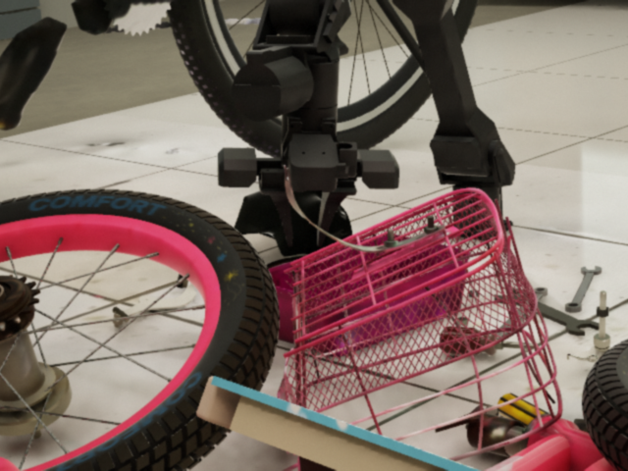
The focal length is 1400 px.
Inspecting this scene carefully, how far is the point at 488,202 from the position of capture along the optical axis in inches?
46.80

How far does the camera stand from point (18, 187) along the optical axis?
2262mm

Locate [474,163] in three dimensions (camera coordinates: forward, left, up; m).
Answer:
(1.722, -0.198, 0.089)

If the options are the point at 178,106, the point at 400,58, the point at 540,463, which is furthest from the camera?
the point at 400,58

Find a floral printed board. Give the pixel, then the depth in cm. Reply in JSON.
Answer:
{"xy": [236, 400], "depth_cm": 66.6}

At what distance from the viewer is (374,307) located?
1.066 metres

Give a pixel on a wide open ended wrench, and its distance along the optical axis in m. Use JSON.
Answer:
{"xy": [549, 311], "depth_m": 1.480}

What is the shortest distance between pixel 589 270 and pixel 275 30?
0.472m

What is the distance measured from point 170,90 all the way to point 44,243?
5.706 ft

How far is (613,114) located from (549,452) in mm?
1520

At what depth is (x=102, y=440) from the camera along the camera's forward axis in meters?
1.073

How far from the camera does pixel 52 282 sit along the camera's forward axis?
1.739m

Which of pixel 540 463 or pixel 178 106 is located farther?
pixel 178 106

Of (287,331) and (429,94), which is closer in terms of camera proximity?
(287,331)

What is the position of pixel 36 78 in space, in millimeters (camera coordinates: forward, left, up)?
(1877, 372, 211)

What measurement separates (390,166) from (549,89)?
1386 millimetres

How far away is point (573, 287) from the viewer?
5.146ft

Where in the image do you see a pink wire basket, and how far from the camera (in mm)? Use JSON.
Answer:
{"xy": [431, 230], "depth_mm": 1164}

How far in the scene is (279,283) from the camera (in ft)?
4.921

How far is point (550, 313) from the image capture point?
1.473 metres
